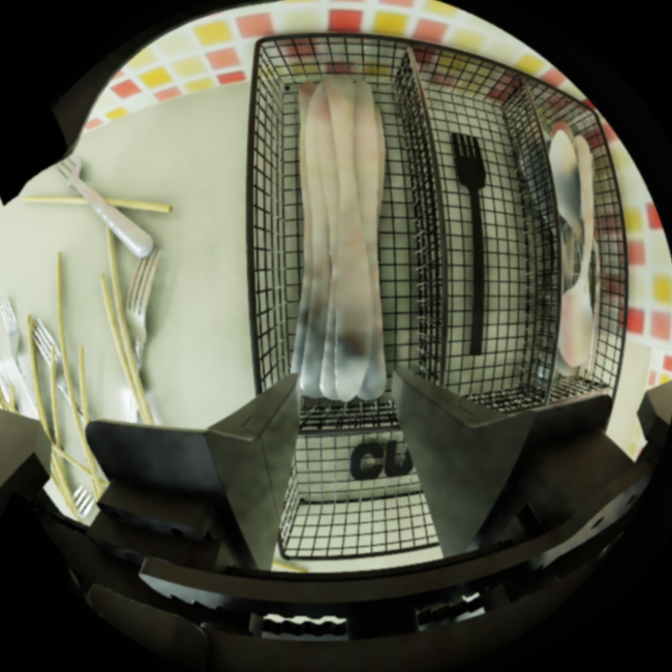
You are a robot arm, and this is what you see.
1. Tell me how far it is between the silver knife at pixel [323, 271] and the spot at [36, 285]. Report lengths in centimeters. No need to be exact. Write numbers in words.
Twenty-five centimetres.
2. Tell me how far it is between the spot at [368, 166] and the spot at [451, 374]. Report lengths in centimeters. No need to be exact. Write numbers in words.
Fourteen centimetres.
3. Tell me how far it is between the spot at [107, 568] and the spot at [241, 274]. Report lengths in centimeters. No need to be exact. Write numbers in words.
Sixteen centimetres.
